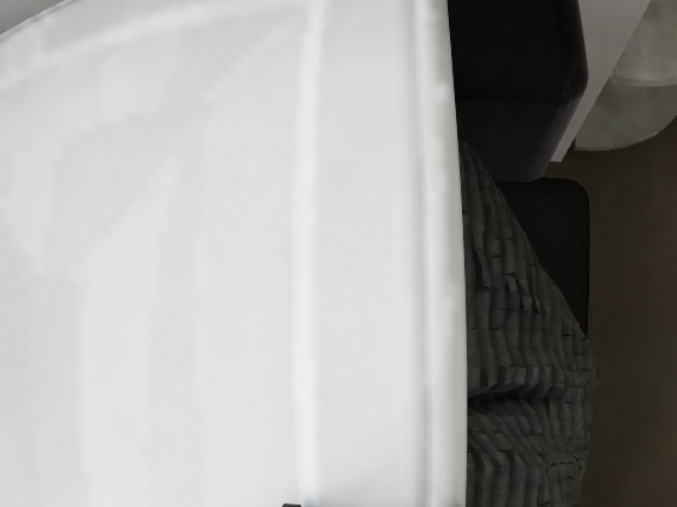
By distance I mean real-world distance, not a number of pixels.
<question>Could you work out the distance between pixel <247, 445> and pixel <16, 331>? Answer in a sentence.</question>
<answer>The distance is about 162 mm.</answer>
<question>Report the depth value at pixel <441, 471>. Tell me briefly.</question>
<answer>Roughly 139 mm from the viewpoint.</answer>
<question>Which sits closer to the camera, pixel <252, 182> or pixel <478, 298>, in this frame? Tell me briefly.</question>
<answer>Going with pixel <252, 182>.</answer>
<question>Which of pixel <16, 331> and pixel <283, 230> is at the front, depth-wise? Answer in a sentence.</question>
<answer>Pixel <283, 230> is closer to the camera.</answer>
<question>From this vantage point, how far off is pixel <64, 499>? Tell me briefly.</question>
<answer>Looks like 188 mm.</answer>
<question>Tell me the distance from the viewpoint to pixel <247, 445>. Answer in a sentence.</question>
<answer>It's 164 mm away.</answer>
